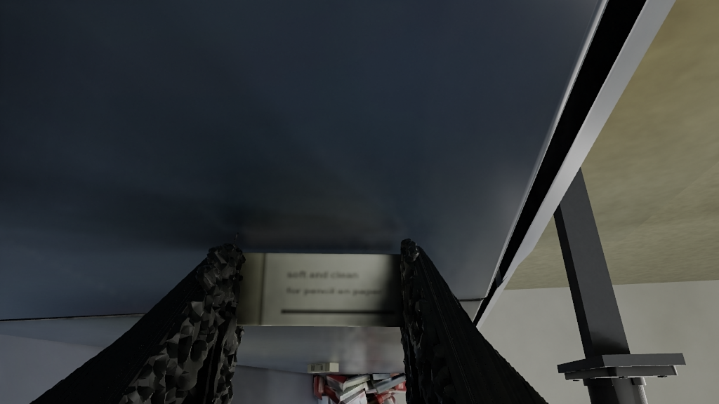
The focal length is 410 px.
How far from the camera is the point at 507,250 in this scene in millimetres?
150

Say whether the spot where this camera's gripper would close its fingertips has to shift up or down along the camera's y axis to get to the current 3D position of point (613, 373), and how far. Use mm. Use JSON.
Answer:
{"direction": "down", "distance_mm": 174}

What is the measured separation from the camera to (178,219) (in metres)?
0.090

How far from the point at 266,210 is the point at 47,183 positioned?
3.9cm

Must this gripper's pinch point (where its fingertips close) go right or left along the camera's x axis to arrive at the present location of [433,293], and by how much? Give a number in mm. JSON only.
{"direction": "right", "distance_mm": 23}

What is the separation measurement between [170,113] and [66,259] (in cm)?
8.7

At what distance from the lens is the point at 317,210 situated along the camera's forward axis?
0.087 meters

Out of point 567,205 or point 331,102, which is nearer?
point 331,102

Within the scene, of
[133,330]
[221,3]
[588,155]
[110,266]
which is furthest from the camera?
[588,155]

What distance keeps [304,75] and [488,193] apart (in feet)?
0.152

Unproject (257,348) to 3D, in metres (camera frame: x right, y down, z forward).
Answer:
(-0.088, 0.126, 0.355)

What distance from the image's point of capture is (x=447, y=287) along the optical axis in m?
0.078

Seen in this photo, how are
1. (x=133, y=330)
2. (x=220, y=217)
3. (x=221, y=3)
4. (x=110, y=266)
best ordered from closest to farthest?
(x=221, y=3), (x=133, y=330), (x=220, y=217), (x=110, y=266)

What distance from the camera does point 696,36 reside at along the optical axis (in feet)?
3.834

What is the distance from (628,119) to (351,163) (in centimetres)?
179.3

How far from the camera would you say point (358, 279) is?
0.099 metres

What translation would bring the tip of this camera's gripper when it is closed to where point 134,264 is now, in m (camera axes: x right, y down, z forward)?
(-0.057, 0.004, 0.020)

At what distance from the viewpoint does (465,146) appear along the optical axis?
0.213 ft

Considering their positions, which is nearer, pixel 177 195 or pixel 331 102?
pixel 331 102

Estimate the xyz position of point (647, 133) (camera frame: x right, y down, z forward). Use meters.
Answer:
(1.128, -0.268, 1.614)

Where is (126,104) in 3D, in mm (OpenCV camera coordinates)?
(-31, -13, 54)

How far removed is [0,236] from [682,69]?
5.483ft

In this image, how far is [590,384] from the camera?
20.67 inches

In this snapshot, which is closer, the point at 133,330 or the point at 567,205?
the point at 133,330

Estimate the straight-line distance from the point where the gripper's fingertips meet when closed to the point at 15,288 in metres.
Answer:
0.124

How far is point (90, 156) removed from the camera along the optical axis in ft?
0.217

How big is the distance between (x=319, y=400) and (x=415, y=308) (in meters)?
0.943
